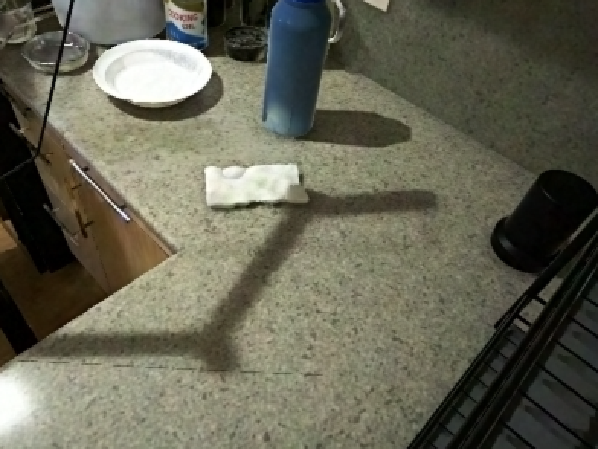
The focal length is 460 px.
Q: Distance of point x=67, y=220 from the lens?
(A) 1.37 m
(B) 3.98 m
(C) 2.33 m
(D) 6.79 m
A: A
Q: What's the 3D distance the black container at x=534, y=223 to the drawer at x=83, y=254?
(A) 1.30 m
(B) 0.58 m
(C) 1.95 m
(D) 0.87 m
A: A
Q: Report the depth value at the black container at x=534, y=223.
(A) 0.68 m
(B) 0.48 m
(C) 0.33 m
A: A
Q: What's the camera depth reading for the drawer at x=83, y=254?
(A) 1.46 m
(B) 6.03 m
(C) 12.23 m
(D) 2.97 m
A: A
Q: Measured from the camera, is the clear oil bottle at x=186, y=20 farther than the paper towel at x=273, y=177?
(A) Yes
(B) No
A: A
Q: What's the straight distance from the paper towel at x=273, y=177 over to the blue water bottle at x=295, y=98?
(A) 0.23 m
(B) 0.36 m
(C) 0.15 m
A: C
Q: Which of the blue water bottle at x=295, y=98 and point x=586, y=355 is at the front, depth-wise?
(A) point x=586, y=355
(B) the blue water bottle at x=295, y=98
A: A
